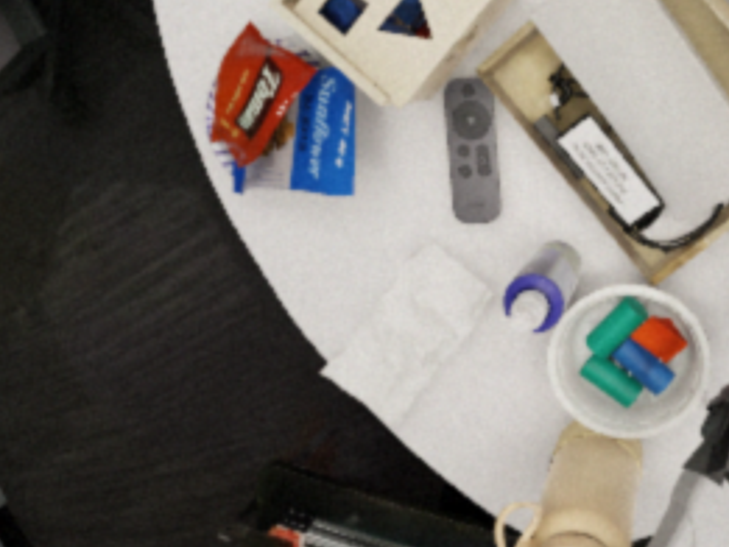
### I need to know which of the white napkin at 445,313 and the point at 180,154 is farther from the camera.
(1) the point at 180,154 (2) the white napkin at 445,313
1

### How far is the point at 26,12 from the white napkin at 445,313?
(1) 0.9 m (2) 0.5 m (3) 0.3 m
1

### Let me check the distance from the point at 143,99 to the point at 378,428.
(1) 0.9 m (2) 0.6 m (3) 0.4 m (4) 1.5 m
1

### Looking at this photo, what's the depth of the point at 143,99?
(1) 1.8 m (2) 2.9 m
1

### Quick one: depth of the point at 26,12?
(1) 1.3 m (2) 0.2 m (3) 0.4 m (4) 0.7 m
1

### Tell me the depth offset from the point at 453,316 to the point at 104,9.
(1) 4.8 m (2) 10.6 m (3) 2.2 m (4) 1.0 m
4

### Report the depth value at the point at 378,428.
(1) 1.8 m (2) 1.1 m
1

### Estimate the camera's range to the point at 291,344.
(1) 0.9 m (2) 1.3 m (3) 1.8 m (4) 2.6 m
3

